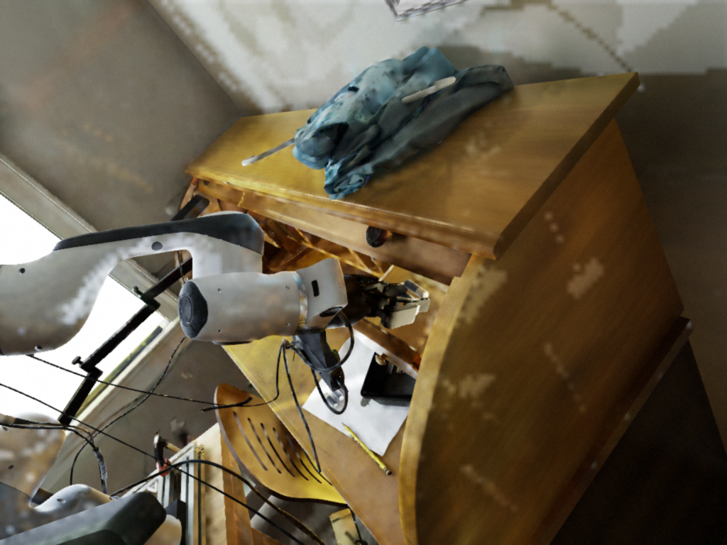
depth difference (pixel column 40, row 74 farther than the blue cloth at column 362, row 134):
0.70 metres
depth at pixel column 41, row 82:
1.30 metres
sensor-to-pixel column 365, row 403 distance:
0.97 metres
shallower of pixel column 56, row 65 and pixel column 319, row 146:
Pixel column 319, row 146
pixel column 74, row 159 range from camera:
1.38 metres
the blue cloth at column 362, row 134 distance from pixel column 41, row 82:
1.18 metres
